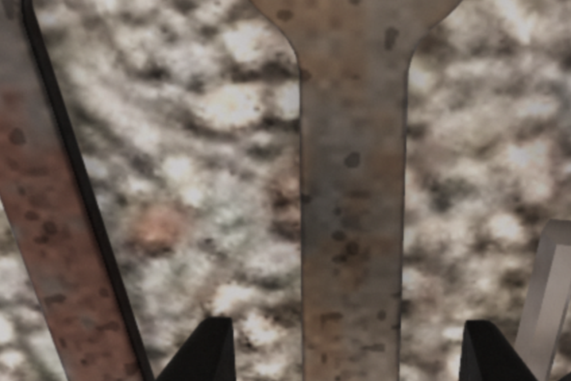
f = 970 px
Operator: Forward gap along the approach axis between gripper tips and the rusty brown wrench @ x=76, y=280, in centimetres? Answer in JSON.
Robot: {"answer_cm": 0.9}
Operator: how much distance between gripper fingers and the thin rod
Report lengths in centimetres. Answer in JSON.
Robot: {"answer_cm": 2.6}
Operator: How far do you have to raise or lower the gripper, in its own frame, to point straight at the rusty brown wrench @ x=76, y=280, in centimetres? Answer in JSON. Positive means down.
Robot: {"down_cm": -0.4}
